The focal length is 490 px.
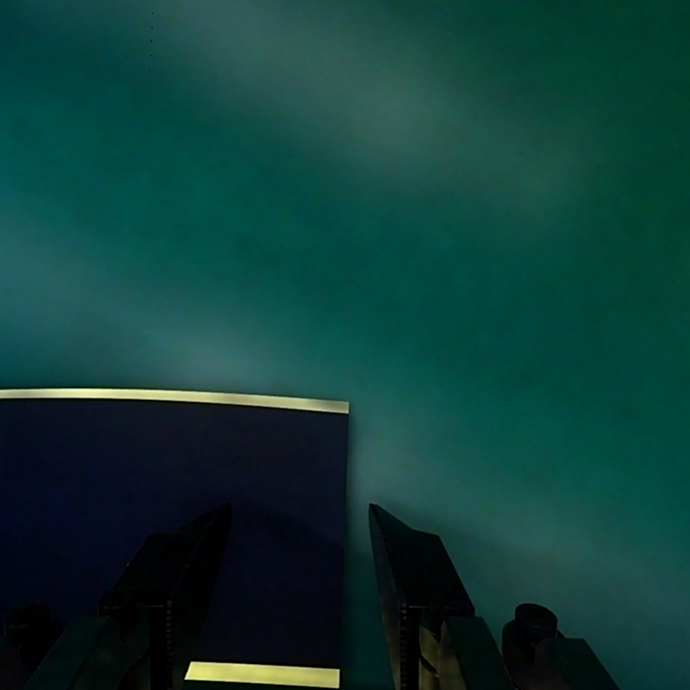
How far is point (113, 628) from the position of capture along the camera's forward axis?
0.074m

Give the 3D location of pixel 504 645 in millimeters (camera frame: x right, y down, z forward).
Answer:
(25, 48, 83)

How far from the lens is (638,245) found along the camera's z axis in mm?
180

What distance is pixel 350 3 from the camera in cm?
18.6

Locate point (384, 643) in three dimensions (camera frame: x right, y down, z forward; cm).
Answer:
(1.2, 9.4, 16.2)

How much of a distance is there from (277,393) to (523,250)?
10.2 centimetres

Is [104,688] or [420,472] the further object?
[420,472]

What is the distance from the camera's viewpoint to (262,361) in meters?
0.170

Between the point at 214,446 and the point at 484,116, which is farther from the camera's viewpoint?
the point at 484,116

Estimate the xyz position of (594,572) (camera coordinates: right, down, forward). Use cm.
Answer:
(8.0, 7.3, 16.8)

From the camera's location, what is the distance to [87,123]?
17.6 centimetres

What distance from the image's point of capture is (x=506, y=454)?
0.558 ft

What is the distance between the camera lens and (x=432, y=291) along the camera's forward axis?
0.574ft

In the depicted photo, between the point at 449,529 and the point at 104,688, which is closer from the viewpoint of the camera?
the point at 104,688

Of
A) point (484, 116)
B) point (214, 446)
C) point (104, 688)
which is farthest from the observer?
point (484, 116)

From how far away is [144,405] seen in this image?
16.1 cm

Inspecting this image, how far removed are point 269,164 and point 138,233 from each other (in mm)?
54

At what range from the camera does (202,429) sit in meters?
0.161

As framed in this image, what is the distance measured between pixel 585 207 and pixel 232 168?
0.429 feet

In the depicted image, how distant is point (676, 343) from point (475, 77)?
0.121 m

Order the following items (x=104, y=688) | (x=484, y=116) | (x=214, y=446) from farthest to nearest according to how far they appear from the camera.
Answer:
(x=484, y=116) → (x=214, y=446) → (x=104, y=688)

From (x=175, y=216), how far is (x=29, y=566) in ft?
0.407

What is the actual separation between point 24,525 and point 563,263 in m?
0.201
